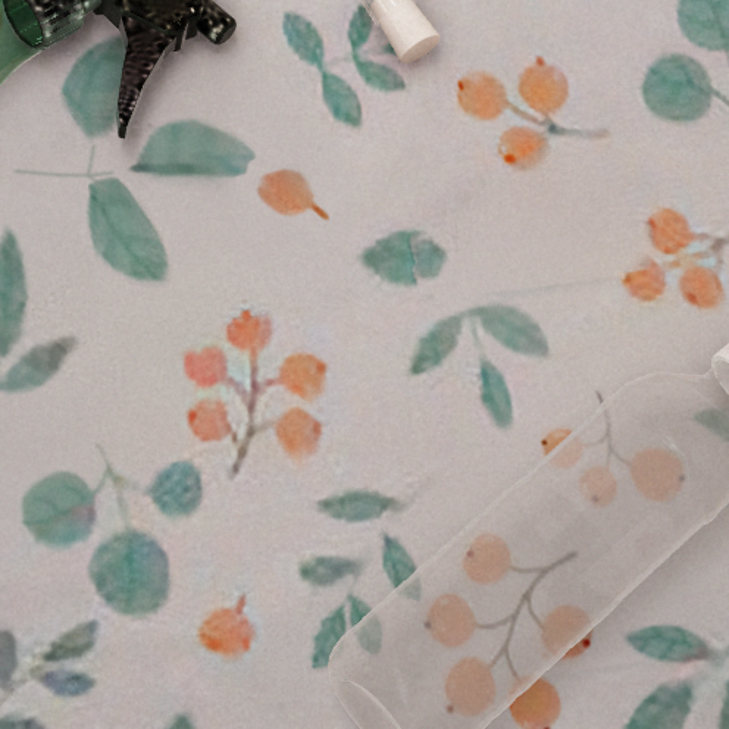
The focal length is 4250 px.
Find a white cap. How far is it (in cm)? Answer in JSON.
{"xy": [406, 31], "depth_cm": 176.0}
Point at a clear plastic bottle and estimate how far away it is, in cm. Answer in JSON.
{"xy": [532, 600], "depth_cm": 161.8}
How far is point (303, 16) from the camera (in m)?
1.78
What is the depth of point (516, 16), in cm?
178.6
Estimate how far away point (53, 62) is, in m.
1.76
